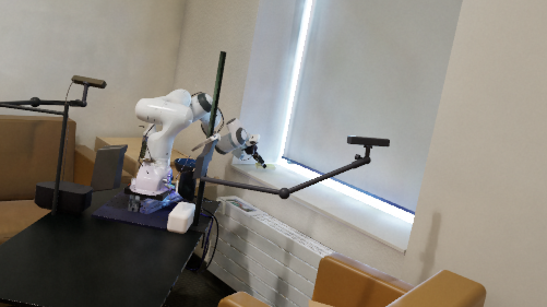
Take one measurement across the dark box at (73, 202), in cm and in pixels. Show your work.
Actual size ≈ 12.8 cm
Opposite edges: (71, 213), (77, 183)
Size in pixels = √((77 - 71)² + (213 - 183)²) = 31 px
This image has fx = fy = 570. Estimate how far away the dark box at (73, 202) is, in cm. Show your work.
Distance from the camera = focal length · actual size / size in pixels = 570 · 12.8 / 31 = 235.4 cm
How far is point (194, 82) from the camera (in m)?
3.676
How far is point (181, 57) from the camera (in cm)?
379.8
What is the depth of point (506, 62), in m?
2.145
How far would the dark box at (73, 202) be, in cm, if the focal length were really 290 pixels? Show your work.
Distance from the camera = focal length · actual size / size in pixels = 290 · 12.8 / 31 = 119.7 cm
